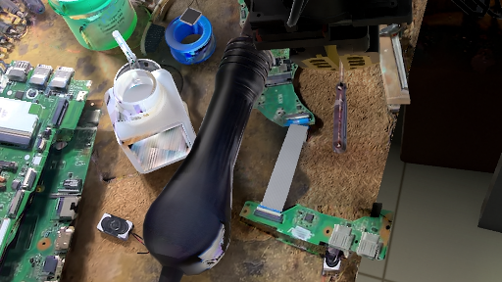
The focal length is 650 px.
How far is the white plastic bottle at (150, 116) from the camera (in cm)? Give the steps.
Real size ≈ 5.2 cm
Edge pixels: (114, 131), (183, 104)
Size in pixels = √((183 - 114)² + (131 - 104)²) = 74 px
Depth = focal length × real size / size in pixels = 650 × 5.2 / 74 = 45.7 cm
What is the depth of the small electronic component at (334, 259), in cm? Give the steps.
Real size ≈ 1.5 cm
Edge pixels: (325, 253), (344, 266)
Size in pixels = √((344 - 325)² + (266 - 253)²) = 23 px
Depth = focal length × real size / size in pixels = 650 × 1.5 / 23 = 42.4 cm
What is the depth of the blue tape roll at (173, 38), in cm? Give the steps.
Real size ≈ 4.2 cm
Edge pixels: (165, 40), (215, 40)
Size in pixels = 215 - 165 = 50 px
Depth = focal length × real size / size in pixels = 650 × 4.2 / 50 = 54.6 cm
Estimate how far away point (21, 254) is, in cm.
46.7
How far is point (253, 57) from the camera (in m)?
0.491
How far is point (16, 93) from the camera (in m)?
0.511
